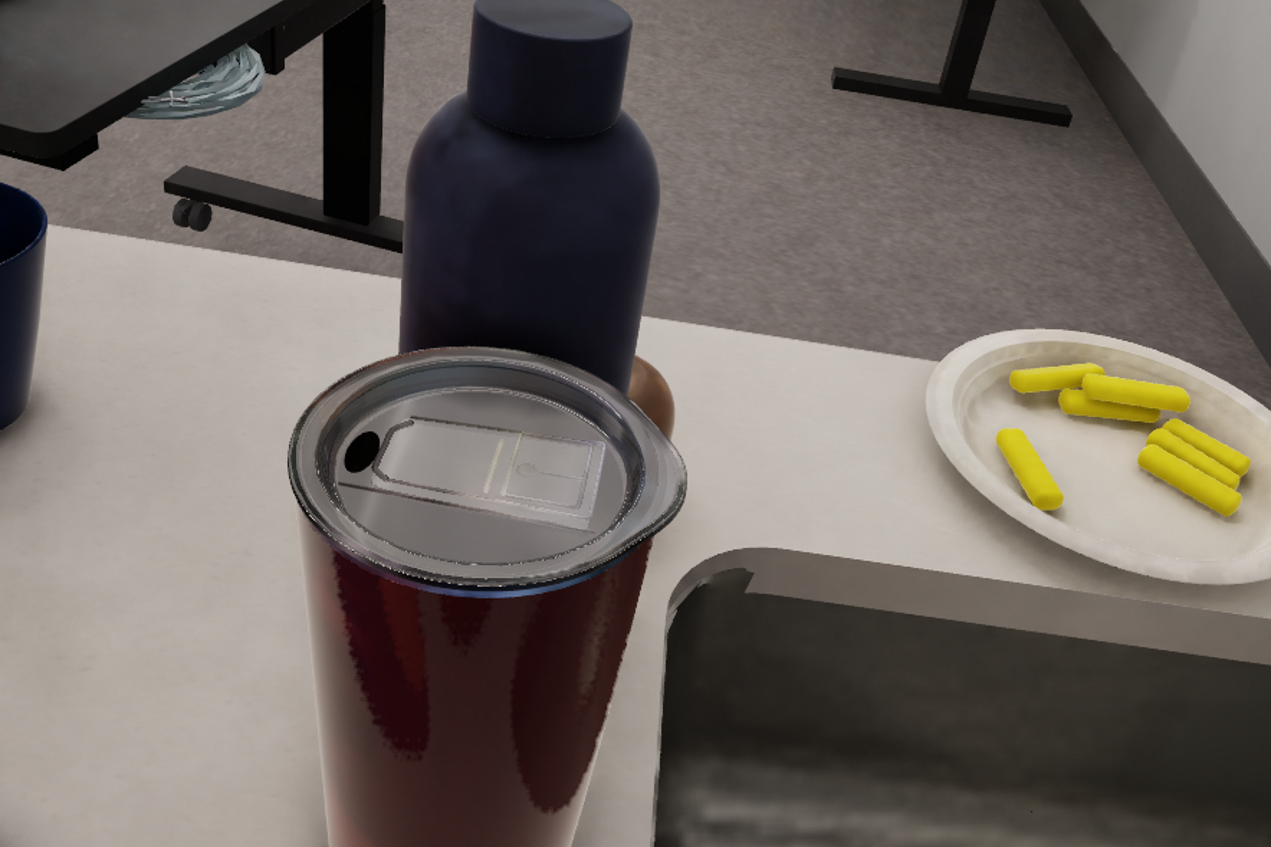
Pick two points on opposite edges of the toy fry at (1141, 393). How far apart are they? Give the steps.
Physical size ≈ 5.2 cm
Edges: (1081, 384), (1190, 401)
Size in the image = √((1190 − 1081)² + (401 − 384)²) = 110 px
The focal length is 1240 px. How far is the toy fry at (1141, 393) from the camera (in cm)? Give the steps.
Depth = focal length × physical size / size in the image = 1240 × 5.2 / 110 = 58.6 cm
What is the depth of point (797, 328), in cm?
226.9
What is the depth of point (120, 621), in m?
0.411
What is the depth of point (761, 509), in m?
0.511
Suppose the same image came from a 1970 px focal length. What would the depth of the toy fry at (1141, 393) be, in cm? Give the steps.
Depth = focal length × physical size / size in the image = 1970 × 5.2 / 110 = 93.1 cm
